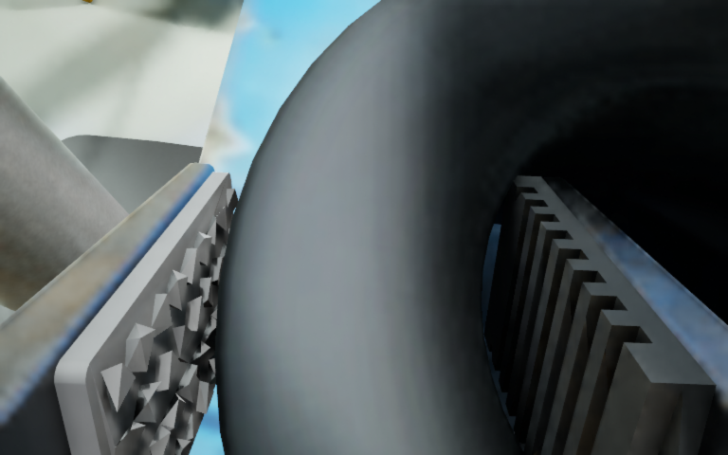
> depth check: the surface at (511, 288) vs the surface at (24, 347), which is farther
The surface at (511, 288).
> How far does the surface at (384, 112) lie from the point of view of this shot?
~63 millimeters.
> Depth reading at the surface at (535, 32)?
~69 millimeters.
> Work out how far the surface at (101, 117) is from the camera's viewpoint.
~999 millimeters.
